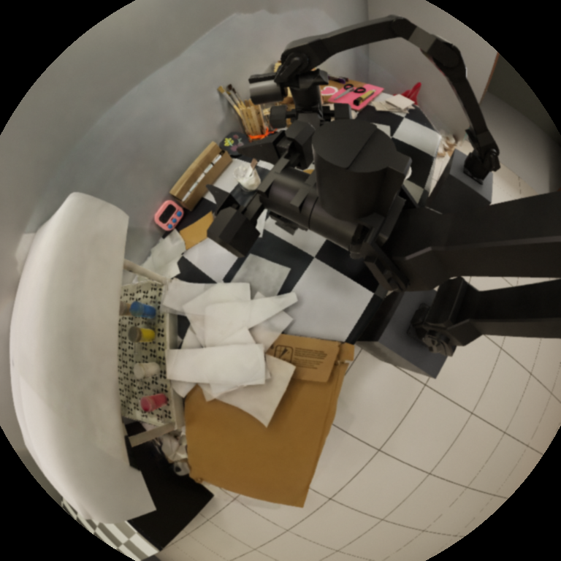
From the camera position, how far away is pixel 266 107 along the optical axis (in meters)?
0.525

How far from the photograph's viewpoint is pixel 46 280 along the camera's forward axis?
15.1 cm

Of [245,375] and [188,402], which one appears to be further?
[188,402]

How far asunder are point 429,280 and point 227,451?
1.440ft

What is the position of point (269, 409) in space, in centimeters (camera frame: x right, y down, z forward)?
(-1.7, 21.3, 31.6)

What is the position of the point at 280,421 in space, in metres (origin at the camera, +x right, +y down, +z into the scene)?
(-0.001, 0.245, 0.325)

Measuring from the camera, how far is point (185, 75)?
0.283 meters

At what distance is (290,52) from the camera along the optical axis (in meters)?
0.208

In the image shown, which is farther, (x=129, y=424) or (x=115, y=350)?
(x=129, y=424)

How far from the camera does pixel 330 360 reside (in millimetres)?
333

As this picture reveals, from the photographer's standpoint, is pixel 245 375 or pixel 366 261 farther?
pixel 245 375

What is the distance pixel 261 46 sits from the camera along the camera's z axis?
34.1 cm

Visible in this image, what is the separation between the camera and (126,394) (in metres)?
0.364

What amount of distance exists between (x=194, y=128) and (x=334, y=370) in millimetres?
593

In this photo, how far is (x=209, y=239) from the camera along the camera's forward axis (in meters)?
0.458

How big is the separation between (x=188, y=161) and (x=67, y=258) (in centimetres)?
38.5

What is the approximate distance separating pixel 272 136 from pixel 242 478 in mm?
587

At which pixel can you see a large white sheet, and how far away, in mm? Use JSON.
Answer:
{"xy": [71, 331], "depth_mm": 162}

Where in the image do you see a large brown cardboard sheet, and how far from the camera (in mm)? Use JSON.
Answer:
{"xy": [296, 423], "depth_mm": 320}
